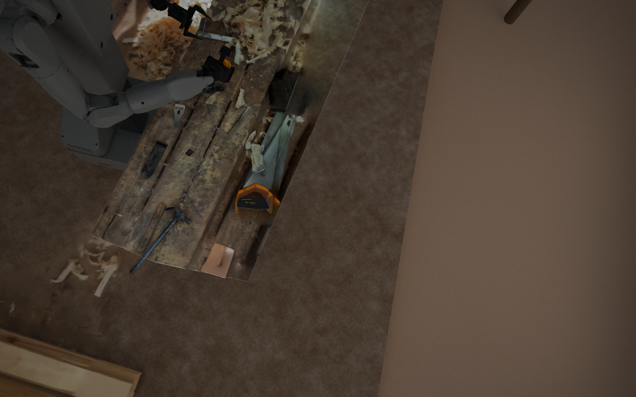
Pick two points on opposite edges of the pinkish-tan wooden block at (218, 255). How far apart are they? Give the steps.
Physical size ≈ 12.8 cm
Endpoints: (212, 274), (223, 245)
Apparent size = sqrt((223 - 212)^2 + (274 - 245)^2) = 31 px
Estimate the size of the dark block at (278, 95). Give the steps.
Physical size ≈ 21.0 cm
Endpoints: (273, 111), (288, 70)
Apparent size = sqrt((288 - 273)^2 + (111 - 70)^2) = 44 px
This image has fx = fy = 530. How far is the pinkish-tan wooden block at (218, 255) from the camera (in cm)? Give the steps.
Distance from the camera = focal length * physical size / apparent size = 530 * 12.8 / 31 = 218.8 cm
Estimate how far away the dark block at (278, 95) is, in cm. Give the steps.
Distance from the camera = focal length * physical size / apparent size = 530 * 21.0 / 44 = 253.0 cm
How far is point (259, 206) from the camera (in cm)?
228.2
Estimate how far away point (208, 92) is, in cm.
238.8
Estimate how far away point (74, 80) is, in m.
1.857
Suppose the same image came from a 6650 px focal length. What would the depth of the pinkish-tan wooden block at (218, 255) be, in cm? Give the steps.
Distance from the camera = focal length * physical size / apparent size = 6650 * 12.8 / 31 = 2745.8 cm
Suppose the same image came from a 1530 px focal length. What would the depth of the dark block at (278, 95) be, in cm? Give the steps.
Distance from the camera = focal length * physical size / apparent size = 1530 * 21.0 / 44 = 730.2 cm
